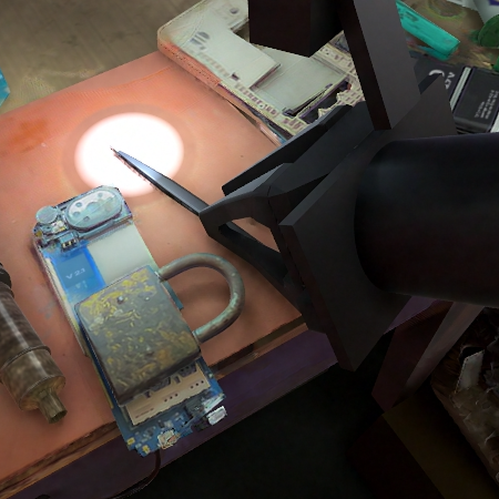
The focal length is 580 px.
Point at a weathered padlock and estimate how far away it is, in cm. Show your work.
Position in the image: (156, 348)
Edge pixels: (96, 356), (240, 276)
Apparent size = √((240 - 96)² + (356 - 276)²) = 165 px
Actual size ≈ 7.5 cm
Depth = focal length × actual size / apparent size = 580 × 7.5 / 165 = 26.4 cm
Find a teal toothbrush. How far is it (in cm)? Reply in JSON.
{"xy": [441, 44], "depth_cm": 34.3}
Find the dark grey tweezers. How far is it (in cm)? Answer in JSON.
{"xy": [181, 196], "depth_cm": 30.4}
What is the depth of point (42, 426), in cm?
25.2
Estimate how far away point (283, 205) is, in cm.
21.1
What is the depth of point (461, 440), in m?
0.702
